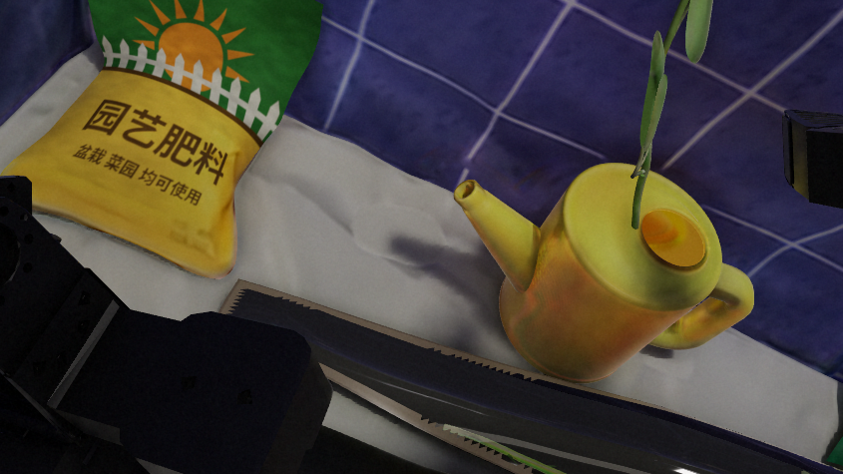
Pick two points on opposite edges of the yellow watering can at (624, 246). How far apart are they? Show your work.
True size ≈ 14.0 cm
Endpoints: (499, 295), (707, 215)
Size in the image = √((707 − 499)² + (295 − 215)²) = 223 px
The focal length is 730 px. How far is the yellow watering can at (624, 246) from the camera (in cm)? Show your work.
Depth = focal length × true size / size in the image = 730 × 14.0 / 223 = 45.8 cm
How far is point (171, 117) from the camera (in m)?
0.491
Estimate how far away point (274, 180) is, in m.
0.534
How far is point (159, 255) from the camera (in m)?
0.483
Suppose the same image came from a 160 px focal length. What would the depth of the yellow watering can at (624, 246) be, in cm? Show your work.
Depth = focal length × true size / size in the image = 160 × 14.0 / 223 = 10.0 cm
